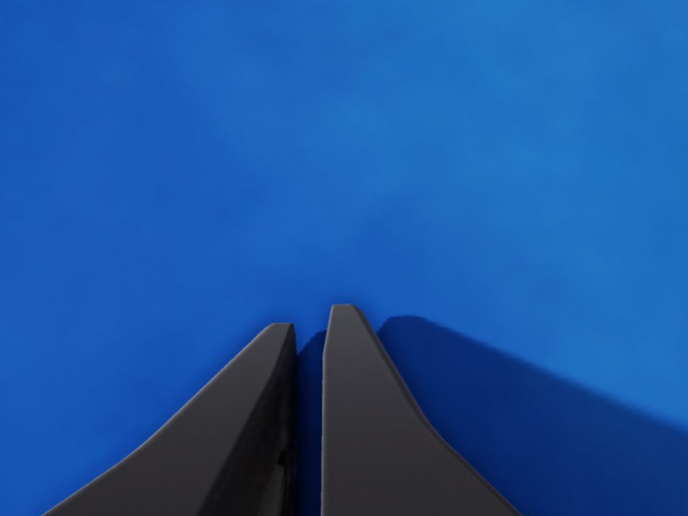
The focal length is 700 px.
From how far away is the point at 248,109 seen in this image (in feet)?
0.315

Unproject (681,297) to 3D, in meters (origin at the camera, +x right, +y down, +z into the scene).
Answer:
(0.044, 0.005, 0.089)

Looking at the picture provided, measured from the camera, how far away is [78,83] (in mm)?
98

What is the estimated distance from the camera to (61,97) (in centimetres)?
9.7

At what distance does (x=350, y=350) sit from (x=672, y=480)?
0.160 ft

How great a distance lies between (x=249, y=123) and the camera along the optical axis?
96 mm

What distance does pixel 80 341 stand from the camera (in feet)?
0.297

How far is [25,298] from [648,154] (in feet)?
0.278

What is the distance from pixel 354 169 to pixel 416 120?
0.011 metres

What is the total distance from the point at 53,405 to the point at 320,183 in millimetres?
44

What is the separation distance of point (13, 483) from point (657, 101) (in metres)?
0.097

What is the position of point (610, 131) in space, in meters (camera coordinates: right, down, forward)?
(0.036, -0.017, 0.094)

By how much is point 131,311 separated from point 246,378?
0.033 metres

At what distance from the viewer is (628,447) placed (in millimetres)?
86

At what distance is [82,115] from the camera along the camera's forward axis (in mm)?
97

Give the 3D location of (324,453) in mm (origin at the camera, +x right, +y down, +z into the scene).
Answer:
(-1, 12, 44)

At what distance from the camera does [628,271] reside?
90 mm

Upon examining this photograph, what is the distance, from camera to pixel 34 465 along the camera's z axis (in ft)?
0.288
